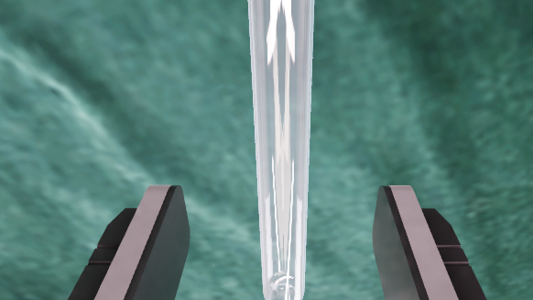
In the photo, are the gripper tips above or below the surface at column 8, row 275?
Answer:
Above
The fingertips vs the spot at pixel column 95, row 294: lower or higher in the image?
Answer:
Higher
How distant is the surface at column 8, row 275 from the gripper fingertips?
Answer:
172 millimeters
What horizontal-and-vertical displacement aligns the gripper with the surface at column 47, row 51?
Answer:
Left 78 millimeters, up 23 millimeters
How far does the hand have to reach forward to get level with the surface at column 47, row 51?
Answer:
52 millimeters
